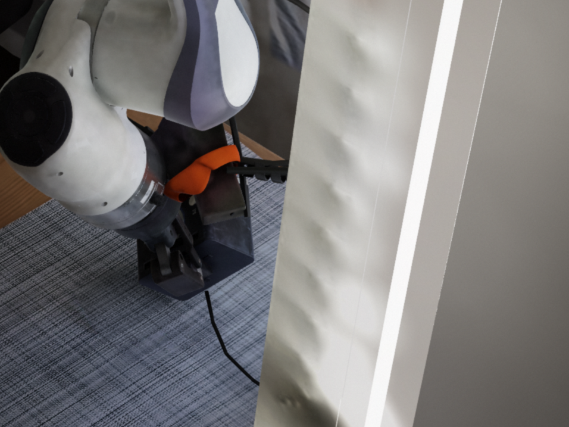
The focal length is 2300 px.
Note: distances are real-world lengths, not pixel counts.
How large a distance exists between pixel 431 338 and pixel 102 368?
1.811 feet

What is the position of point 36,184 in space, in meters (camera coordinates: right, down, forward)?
(-0.193, -0.023, 1.790)

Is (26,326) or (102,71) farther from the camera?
(26,326)

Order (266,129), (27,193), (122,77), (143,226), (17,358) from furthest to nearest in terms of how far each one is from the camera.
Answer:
1. (266,129)
2. (27,193)
3. (17,358)
4. (143,226)
5. (122,77)

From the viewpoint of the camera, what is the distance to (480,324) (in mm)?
1527

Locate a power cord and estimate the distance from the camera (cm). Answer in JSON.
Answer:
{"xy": [222, 342], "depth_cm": 205.8}

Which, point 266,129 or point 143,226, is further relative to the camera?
point 266,129

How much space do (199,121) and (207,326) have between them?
0.358 m

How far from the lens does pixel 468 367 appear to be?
5.112 ft

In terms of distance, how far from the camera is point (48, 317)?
208.8cm

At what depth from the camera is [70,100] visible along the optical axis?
1.751 metres

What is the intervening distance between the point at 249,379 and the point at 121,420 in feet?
0.412

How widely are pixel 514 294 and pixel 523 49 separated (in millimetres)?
191

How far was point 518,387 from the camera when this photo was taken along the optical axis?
1.535 metres

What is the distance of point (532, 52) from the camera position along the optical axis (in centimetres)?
136.8

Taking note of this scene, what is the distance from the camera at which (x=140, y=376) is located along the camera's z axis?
2.048 m

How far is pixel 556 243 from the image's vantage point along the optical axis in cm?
144.0

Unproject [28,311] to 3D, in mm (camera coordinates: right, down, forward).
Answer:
(-233, 89, 2090)
